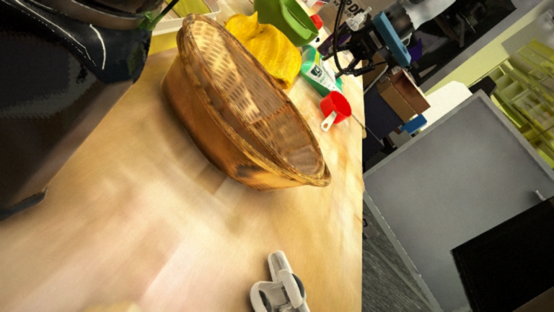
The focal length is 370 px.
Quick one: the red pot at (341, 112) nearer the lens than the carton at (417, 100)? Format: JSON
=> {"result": true}
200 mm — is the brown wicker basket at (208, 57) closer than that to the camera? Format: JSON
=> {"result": false}
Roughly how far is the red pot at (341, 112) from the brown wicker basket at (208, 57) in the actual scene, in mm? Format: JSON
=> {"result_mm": 505}
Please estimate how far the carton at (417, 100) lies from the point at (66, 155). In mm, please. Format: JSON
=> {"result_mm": 2764}
